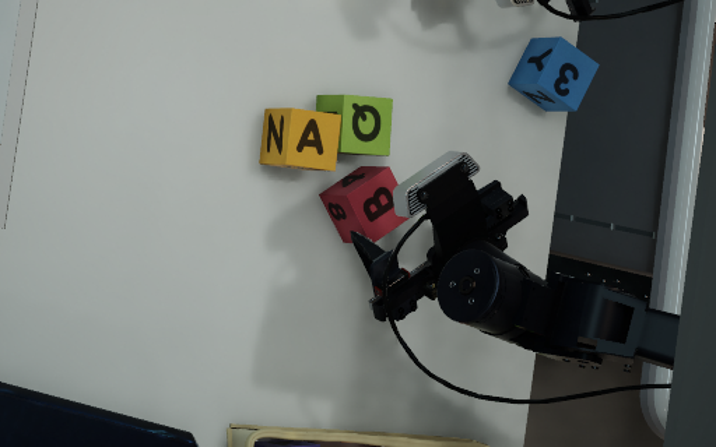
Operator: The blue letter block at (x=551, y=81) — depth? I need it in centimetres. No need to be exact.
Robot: 255
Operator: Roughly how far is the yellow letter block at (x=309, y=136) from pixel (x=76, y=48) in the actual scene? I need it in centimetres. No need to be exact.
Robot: 22
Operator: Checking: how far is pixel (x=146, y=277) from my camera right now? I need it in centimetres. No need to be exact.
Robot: 241
